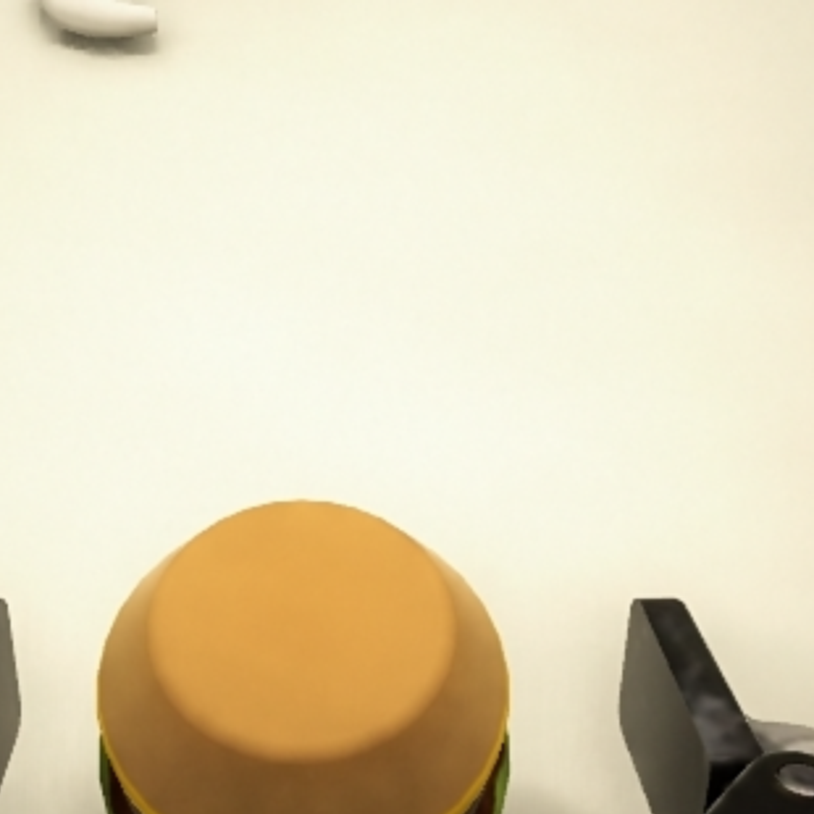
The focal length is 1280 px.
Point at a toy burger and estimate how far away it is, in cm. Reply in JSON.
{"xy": [311, 705], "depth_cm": 13.6}
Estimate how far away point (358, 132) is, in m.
0.302
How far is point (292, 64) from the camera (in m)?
0.320
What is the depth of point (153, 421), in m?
0.244
